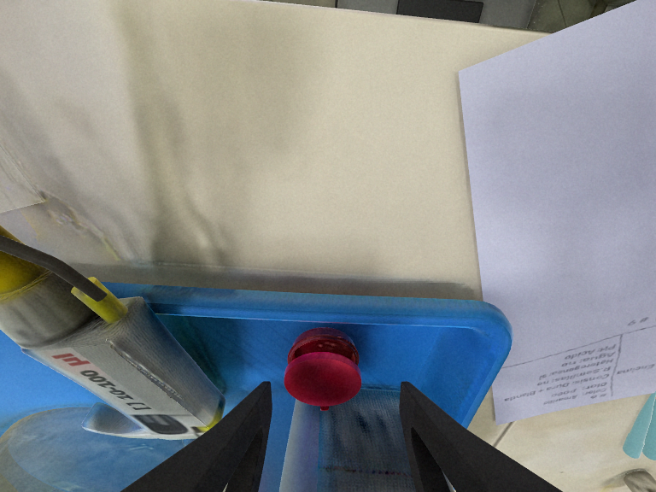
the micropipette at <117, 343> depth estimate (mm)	83
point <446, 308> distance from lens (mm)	105
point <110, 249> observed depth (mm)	115
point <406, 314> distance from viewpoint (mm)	103
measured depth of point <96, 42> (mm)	80
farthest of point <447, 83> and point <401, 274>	point <401, 274>
